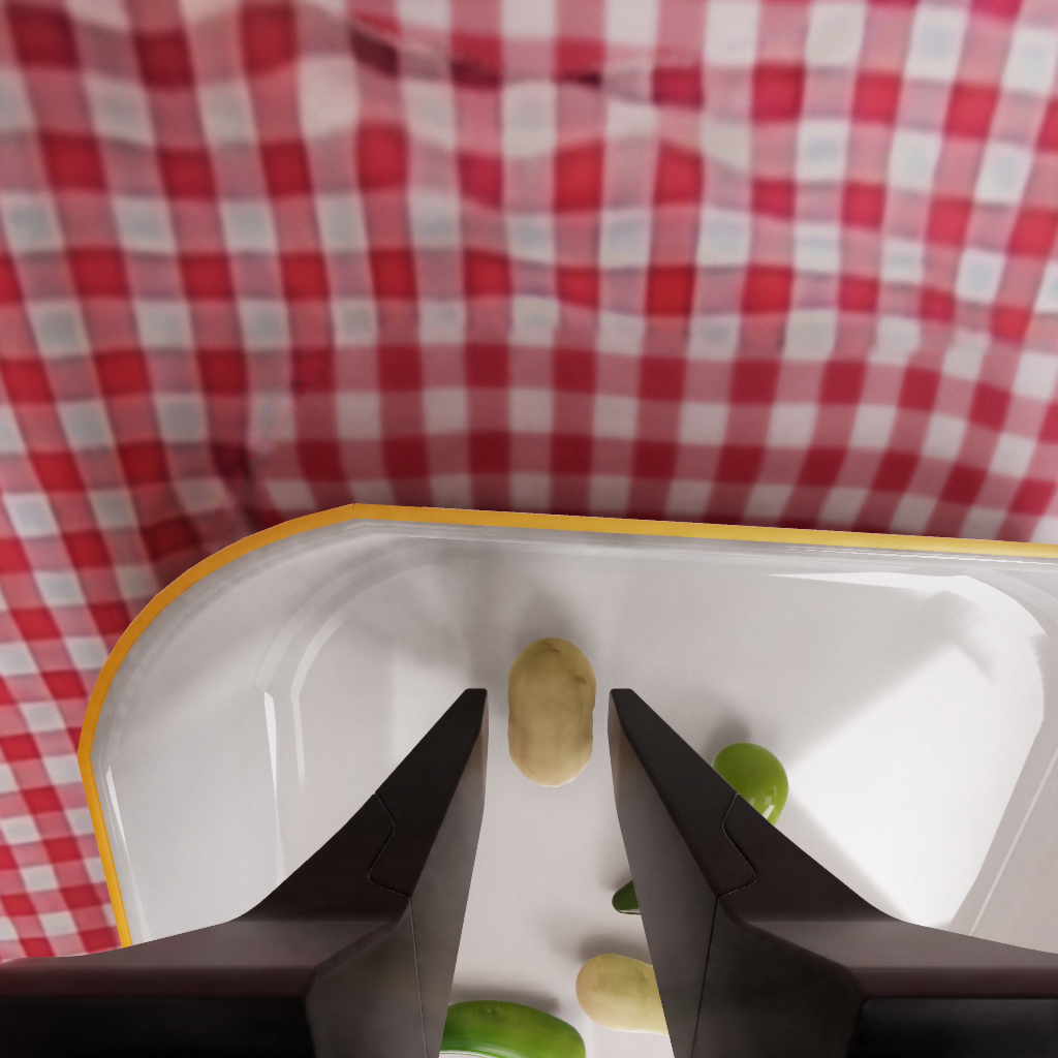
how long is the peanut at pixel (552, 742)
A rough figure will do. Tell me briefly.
Looks like 3 centimetres.
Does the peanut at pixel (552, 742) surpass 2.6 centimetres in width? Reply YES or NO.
NO
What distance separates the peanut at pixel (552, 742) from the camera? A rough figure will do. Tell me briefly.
Around 11 centimetres.
